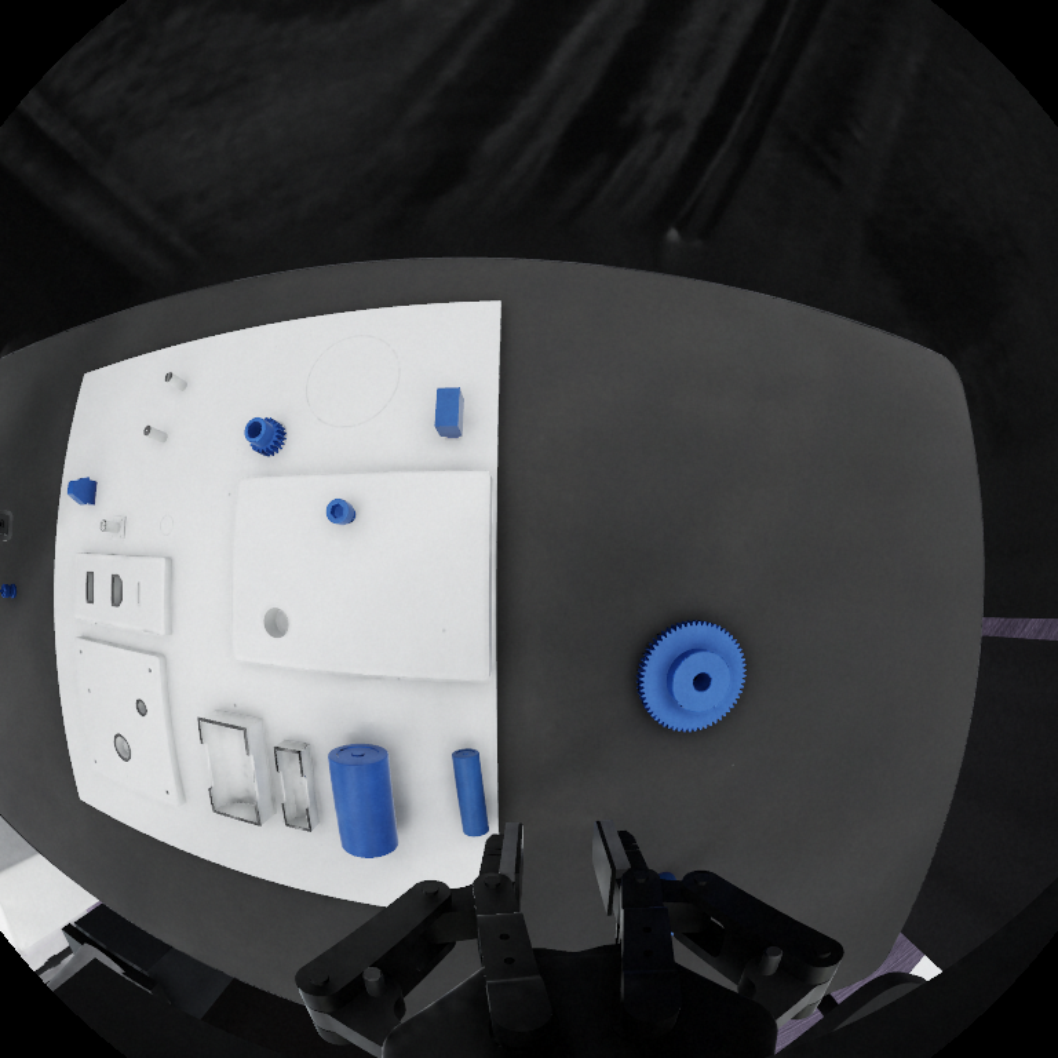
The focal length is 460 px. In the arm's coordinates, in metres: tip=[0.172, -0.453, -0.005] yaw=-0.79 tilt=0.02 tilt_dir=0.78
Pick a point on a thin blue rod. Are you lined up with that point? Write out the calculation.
Thin blue rod: at (471, 798)
Spot straight below the gripper: (550, 767)
Offset right in the picture ≈ -0.042 m
Offset up in the picture ≈ -0.010 m
Picture right, in the arm's axes = (cos(yaw), sin(yaw)) = (cos(-0.79), sin(-0.79)) = (0.704, -0.710)
Picture up, in the arm's axes = (-sin(yaw), cos(yaw)) = (0.710, 0.704)
Move = offset right × picture right + offset up × picture up = -0.042 × (0.704, -0.710) + (-0.010) × (0.710, 0.704) = (-0.037, 0.023) m
Target = tip + move = (0.172, -0.453) + (-0.037, 0.023) = (0.135, -0.430) m
Distance to move = √((-0.037)² + 0.023²) = 0.044 m
Lined up (within 0.02 m)? 0.044 ≥ 0.02, so no
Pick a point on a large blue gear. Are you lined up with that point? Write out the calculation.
Large blue gear: at (660, 692)
Spot straight below the gripper: (550, 767)
Offset right in the picture ≈ 0.058 m
Offset up in the picture ≈ 0.045 m
Picture right, in the arm's axes = (cos(yaw), sin(yaw)) = (cos(-0.79), sin(-0.79)) = (0.704, -0.710)
Picture up, in the arm's axes = (-sin(yaw), cos(yaw)) = (0.710, 0.704)
Move = offset right × picture right + offset up × picture up = 0.058 × (0.704, -0.710) + 0.045 × (0.710, 0.704) = (0.073, -0.010) m
Target = tip + move = (0.172, -0.453) + (0.073, -0.010) = (0.245, -0.463) m
Distance to move = √(0.073² + (-0.010)²) = 0.074 m
Lined up (within 0.02 m)? 0.074 ≥ 0.02, so no
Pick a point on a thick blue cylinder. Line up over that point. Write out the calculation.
Thick blue cylinder: at (369, 788)
Spot straight below the gripper: (550, 767)
Offset right in the picture ≈ -0.092 m
Offset up in the picture ≈ -0.002 m
Picture right, in the arm's axes = (cos(yaw), sin(yaw)) = (cos(-0.79), sin(-0.79)) = (0.704, -0.710)
Picture up, in the arm's axes = (-sin(yaw), cos(yaw)) = (0.710, 0.704)
Move = offset right × picture right + offset up × picture up = -0.092 × (0.704, -0.710) + (-0.002) × (0.710, 0.704) = (-0.066, 0.064) m
Target = tip + move = (0.172, -0.453) + (-0.066, 0.064) = (0.106, -0.389) m
Distance to move = √((-0.066)² + 0.064²) = 0.092 m
Lined up before moving (within 0.02 m)? 0.092 ≥ 0.02, so no
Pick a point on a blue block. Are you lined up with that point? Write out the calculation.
Blue block: at (452, 404)
Spot straight below the gripper: (550, 767)
Offset right in the picture ≈ -0.050 m
Offset up in the picture ≈ 0.193 m
Picture right, in the arm's axes = (cos(yaw), sin(yaw)) = (cos(-0.79), sin(-0.79)) = (0.704, -0.710)
Picture up, in the arm's axes = (-sin(yaw), cos(yaw)) = (0.710, 0.704)
Move = offset right × picture right + offset up × picture up = -0.050 × (0.704, -0.710) + 0.193 × (0.710, 0.704) = (0.102, 0.171) m
Target = tip + move = (0.172, -0.453) + (0.102, 0.171) = (0.274, -0.282) m
Distance to move = √(0.102² + 0.171²) = 0.199 m
Lined up (within 0.02 m)? 0.199 ≥ 0.02, so no
